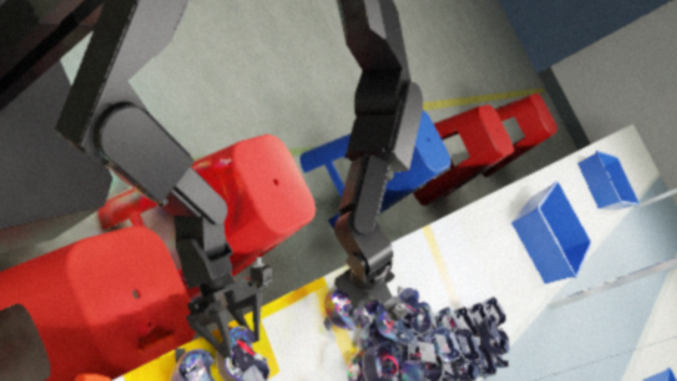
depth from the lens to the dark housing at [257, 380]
1.19 m
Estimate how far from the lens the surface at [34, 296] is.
1.36 m
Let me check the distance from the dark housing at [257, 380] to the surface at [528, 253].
1.59 m
